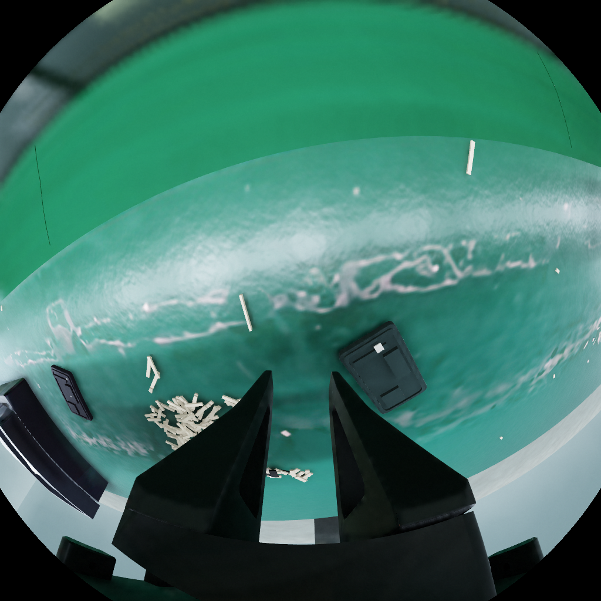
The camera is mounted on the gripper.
Compare the depth of point (315, 49) and point (181, 478). Which is farther?
Point (315, 49).
In this picture, how far from the camera is point (355, 62)? Round it.
10 cm.
Is point (341, 491) or point (318, 88) the nearer one?
Point (341, 491).
Guess how far point (106, 203) is from the lens. Round it.
12 cm.
Please report the distance between the lens and point (343, 422). Round it.
7 cm.
Find the real distance, not the image one, between point (181, 478) and point (355, 62). Round it.
20 cm.
dist point (341, 491) to point (106, 203)? Round it.
21 cm.
